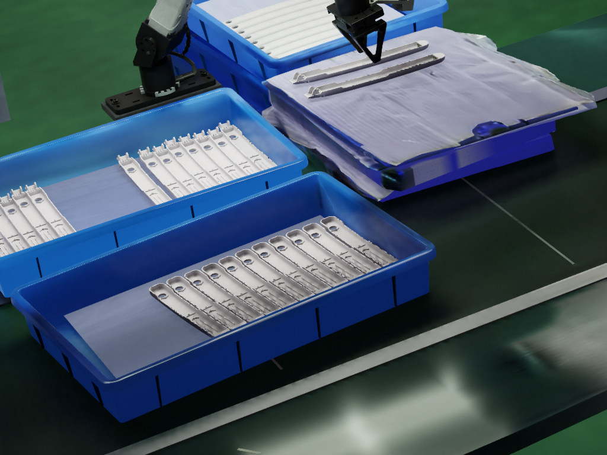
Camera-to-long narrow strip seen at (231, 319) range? about 3.30 metres
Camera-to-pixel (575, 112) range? about 3.61 metres
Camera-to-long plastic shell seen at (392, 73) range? about 3.80 metres
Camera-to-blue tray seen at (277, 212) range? about 3.53 metres
